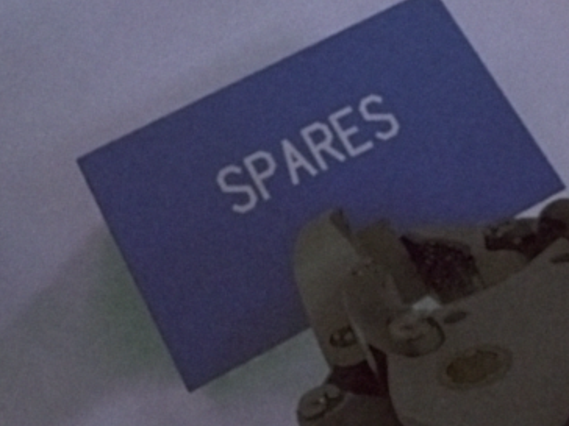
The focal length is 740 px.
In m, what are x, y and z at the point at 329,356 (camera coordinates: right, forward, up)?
(0.010, 0.179, -0.034)

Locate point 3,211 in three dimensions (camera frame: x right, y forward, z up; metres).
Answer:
(-0.122, 0.311, 0.001)

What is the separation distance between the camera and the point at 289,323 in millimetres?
233

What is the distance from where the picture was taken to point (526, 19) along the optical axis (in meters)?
0.350

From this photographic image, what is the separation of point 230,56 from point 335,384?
20.2cm

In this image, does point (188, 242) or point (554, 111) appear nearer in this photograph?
point (188, 242)

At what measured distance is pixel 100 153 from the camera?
240mm

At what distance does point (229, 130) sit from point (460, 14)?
6.26 inches

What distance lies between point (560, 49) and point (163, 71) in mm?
185

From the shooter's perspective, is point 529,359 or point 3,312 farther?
point 3,312

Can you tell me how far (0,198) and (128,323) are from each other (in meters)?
0.078

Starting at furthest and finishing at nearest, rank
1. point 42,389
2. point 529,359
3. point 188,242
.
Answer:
point 42,389
point 188,242
point 529,359

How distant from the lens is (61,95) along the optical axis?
32.4 centimetres

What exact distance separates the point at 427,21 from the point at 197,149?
9.3cm

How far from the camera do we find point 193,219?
0.779ft

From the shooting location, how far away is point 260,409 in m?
0.303

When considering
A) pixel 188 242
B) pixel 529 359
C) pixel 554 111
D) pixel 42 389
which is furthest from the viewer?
pixel 554 111

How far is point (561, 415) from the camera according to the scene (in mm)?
108

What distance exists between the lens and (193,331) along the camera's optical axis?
230 millimetres

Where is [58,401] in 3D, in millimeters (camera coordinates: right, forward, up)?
(-92, 297, -76)

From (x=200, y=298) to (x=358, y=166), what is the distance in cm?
6.8

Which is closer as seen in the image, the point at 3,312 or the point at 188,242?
the point at 188,242

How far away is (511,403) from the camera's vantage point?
11.9 cm
